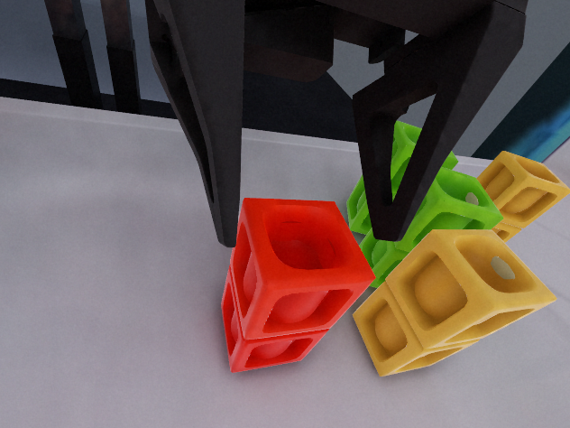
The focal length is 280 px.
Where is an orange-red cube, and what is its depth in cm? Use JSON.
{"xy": [299, 277], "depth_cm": 9.3}
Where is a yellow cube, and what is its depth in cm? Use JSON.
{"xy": [456, 293], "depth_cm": 12.8}
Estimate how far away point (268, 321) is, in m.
0.120
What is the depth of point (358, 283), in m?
0.102
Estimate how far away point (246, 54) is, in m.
0.111
